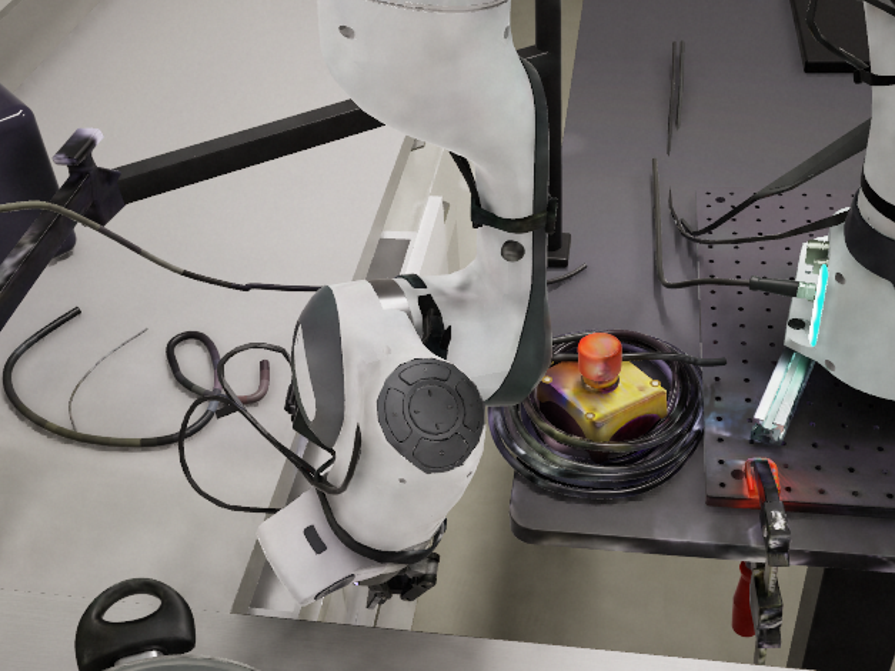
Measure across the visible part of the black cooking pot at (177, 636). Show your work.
Actual size: about 7.9 cm
Edges: (75, 632), (191, 609)
Size in pixels = sqrt((191 - 75)^2 + (632 - 609)^2) = 118 px
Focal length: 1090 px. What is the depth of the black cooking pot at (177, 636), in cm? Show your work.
Depth = focal length * actual size / size in pixels = 1090 * 7.9 / 118 = 73.0 cm
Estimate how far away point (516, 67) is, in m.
0.638
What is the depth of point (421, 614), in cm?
195.5
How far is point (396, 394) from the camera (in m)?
0.656
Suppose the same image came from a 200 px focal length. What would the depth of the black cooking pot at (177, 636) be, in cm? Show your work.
Depth = focal length * actual size / size in pixels = 200 * 7.9 / 118 = 13.4 cm
